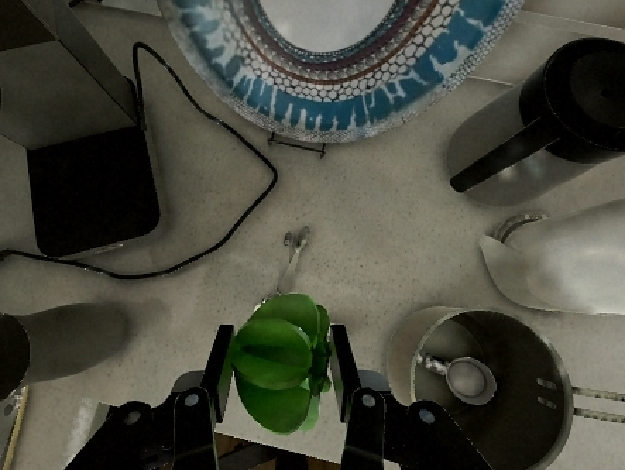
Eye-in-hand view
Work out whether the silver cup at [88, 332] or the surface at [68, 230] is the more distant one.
The surface at [68, 230]
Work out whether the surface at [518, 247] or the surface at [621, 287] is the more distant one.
The surface at [518, 247]
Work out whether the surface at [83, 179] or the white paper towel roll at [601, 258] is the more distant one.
The surface at [83, 179]
